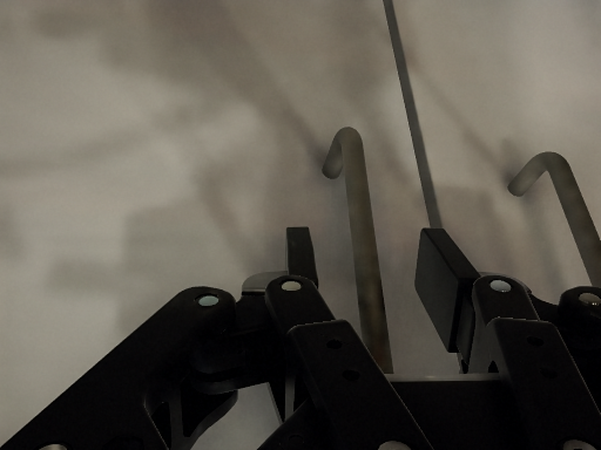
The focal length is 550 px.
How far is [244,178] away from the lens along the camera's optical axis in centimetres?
20.9

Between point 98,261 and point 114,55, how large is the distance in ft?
0.329

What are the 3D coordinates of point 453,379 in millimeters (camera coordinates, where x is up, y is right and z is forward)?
(-28, 28, 100)

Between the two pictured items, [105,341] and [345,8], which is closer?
[105,341]

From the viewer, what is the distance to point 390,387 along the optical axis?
0.282 feet

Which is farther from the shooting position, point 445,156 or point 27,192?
point 445,156

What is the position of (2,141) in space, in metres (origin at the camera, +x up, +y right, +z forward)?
(0.030, -0.106, 0.196)

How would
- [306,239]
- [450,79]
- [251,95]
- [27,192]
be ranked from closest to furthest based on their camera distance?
[306,239] < [27,192] < [251,95] < [450,79]

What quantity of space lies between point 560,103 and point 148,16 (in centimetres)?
20.6

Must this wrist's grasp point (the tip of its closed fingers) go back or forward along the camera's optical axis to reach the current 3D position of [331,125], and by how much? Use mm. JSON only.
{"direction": "forward", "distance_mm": 61}

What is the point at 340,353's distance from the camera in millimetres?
94

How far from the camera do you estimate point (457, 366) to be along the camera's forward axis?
183mm

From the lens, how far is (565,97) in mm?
281

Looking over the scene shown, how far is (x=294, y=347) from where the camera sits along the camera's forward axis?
10.1 centimetres

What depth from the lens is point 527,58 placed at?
0.967 ft

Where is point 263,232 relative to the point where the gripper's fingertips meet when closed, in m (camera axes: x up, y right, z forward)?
(0.007, -0.033, 0.024)

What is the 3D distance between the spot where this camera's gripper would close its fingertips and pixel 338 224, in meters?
0.034

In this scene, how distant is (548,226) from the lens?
0.747ft

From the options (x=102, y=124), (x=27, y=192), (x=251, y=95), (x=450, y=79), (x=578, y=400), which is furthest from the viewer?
(x=450, y=79)

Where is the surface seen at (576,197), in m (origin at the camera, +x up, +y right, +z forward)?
(0.010, 0.100, 0.197)

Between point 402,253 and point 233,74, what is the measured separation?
4.26 inches

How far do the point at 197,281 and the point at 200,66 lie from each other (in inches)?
4.17

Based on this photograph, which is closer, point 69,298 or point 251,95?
point 69,298

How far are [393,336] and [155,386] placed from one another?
106 millimetres

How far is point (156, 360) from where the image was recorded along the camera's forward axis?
0.320 ft

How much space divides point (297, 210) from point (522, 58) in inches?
6.75

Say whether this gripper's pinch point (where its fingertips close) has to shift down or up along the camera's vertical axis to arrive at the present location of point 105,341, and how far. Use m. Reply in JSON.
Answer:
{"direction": "down", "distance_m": 0.026}
